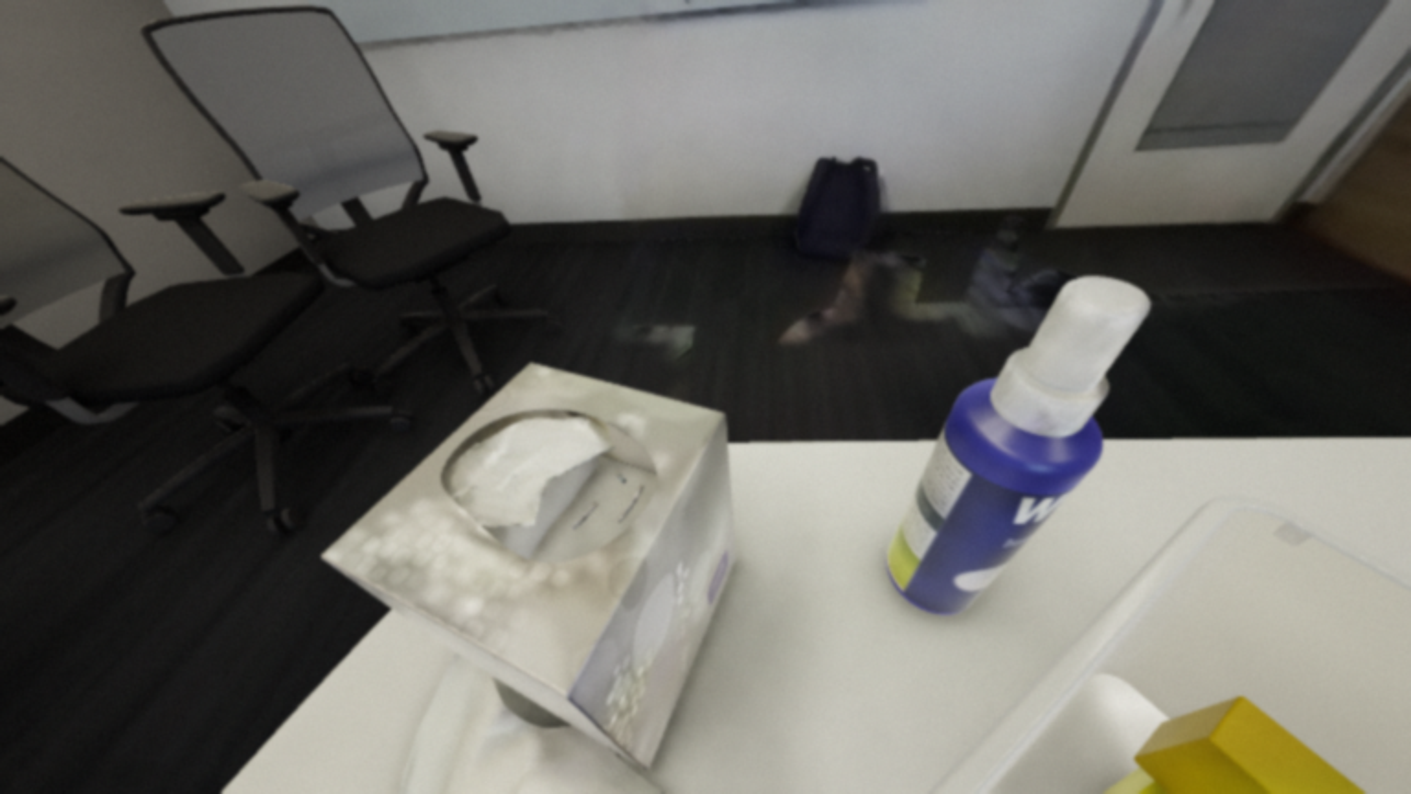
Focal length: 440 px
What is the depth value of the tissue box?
140 millimetres
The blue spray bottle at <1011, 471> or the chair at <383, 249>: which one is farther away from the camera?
The chair
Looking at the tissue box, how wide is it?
159 millimetres
